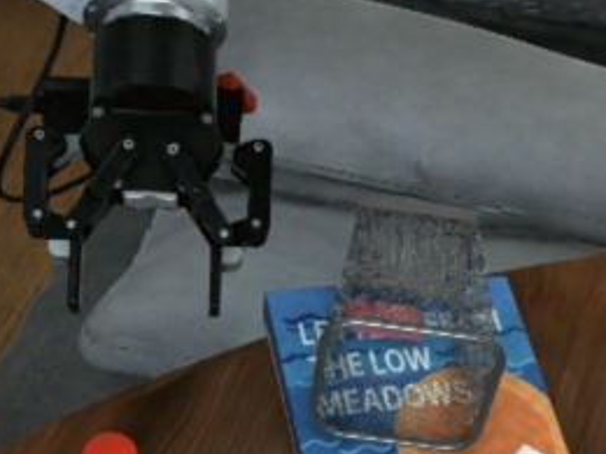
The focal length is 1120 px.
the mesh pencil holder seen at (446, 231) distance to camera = 2.3 ft
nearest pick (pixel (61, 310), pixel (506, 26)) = pixel (61, 310)
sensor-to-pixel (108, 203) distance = 2.2 ft
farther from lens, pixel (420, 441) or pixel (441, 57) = pixel (441, 57)
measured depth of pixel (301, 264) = 4.0 ft
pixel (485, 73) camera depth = 4.4 ft
